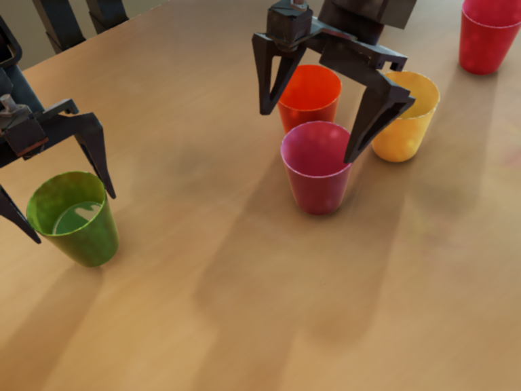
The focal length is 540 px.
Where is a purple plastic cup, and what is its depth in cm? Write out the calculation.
Position in the image: (306, 146)
Opposite edges: (313, 121), (322, 215)
Size in pixels = √((322 - 313)² + (215 - 121)²) = 94 px
True size ≈ 10.1 cm
Depth = focal length · true size / size in pixels = 540 · 10.1 / 94 = 58.0 cm
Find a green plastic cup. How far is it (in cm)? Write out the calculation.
Position in the image: (74, 222)
Opposite edges: (42, 184), (118, 246)
Size in pixels = √((118 - 42)² + (246 - 184)²) = 98 px
True size ≈ 9.8 cm
Depth = focal length · true size / size in pixels = 540 · 9.8 / 98 = 54.0 cm
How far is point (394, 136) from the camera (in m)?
0.59
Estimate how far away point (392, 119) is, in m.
0.48
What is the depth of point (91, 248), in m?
0.53
